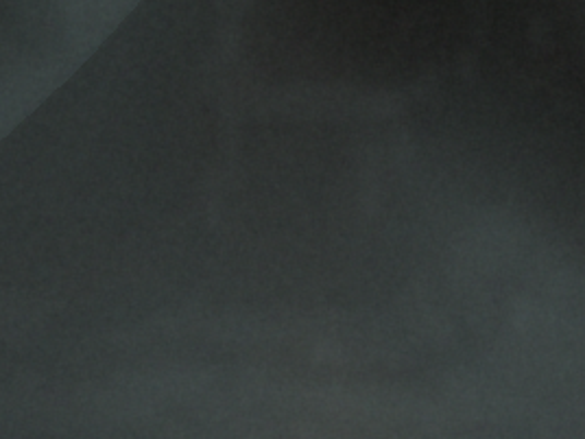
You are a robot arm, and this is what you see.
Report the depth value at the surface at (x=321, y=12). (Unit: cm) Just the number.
11.1

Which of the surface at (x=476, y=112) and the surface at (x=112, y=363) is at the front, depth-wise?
surface at (x=476, y=112)

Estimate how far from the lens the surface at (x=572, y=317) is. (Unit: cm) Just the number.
11.1

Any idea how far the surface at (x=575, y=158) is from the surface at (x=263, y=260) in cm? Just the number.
3.9

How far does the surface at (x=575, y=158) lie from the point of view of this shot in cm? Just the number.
10.5

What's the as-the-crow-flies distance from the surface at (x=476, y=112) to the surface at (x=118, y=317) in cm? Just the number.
5.4

